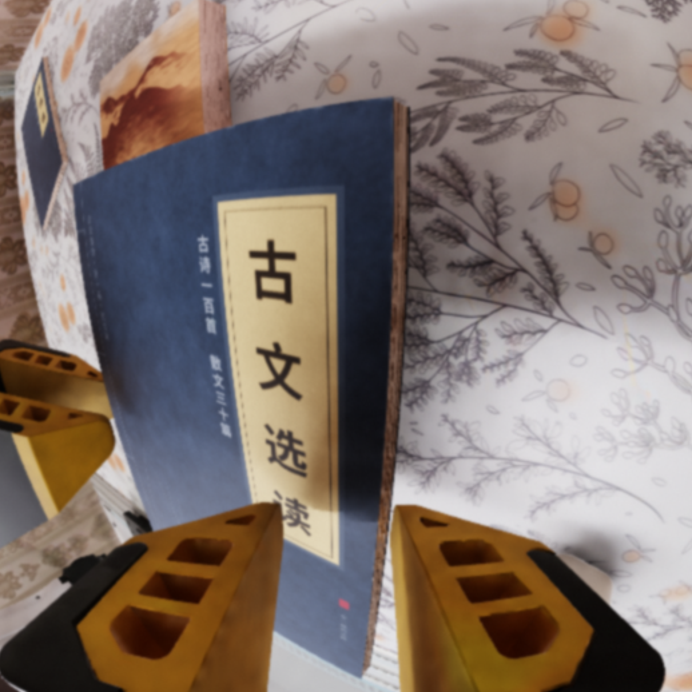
Operator: Depth reading at the dark blue book at pixel (261, 350)?
Robot: 85 mm.
Operator: Relative to the surface at (307, 425), how far back does the surface at (136, 148) sit?
Robot: 109 mm.
Operator: Estimate depth: the surface at (380, 402).
Robot: 73 mm.
